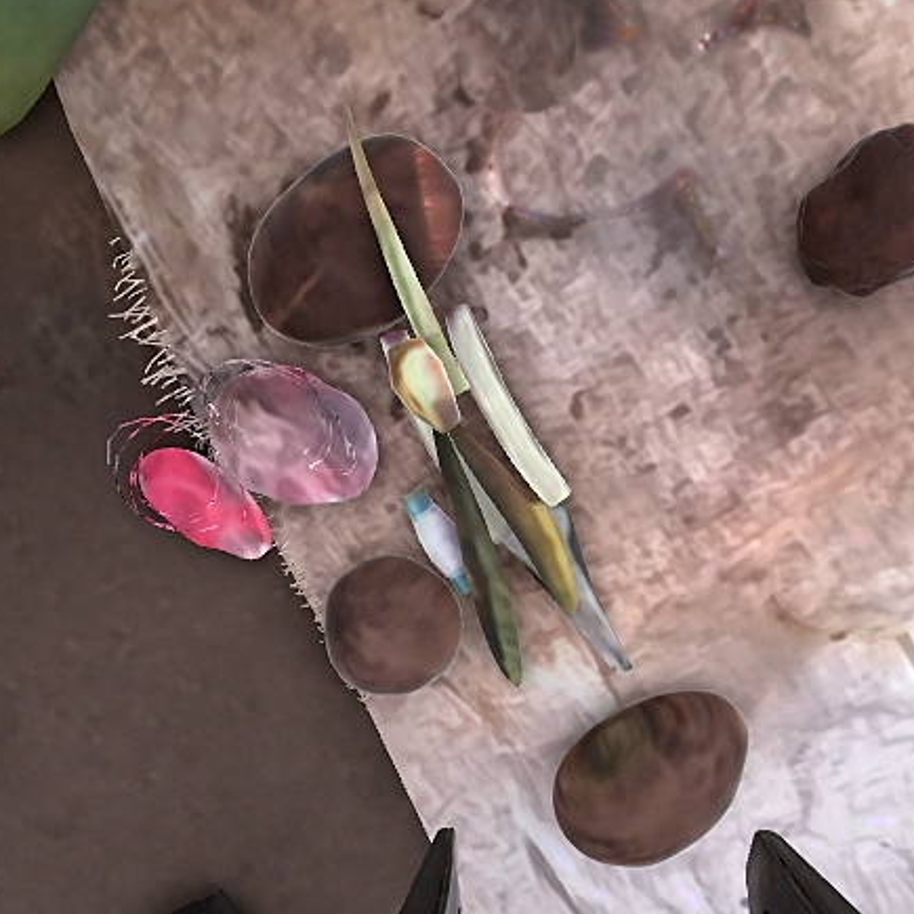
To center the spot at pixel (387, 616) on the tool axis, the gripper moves 7 cm left and 3 cm down.
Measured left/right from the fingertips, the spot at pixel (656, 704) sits 6 cm right.
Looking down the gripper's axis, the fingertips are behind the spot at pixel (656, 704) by 13 cm.
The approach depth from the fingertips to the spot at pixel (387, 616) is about 13 cm.
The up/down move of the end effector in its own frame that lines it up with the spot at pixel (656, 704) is 8 cm down.
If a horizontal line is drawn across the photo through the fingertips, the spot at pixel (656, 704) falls above it.
